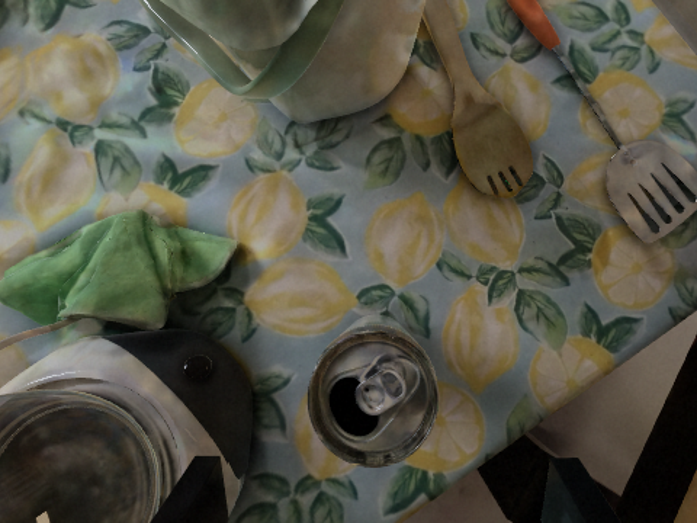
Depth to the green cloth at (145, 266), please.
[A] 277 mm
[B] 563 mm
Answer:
[A]
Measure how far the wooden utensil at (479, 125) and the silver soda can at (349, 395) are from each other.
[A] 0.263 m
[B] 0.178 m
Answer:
[A]
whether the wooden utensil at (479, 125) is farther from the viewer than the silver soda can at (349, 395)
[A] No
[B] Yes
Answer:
[B]
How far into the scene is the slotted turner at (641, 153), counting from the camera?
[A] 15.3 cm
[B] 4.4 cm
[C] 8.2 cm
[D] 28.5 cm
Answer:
[D]
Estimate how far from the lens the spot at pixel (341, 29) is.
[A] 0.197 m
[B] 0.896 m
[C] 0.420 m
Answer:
[A]
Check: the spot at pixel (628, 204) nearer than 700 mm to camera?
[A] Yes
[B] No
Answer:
[A]
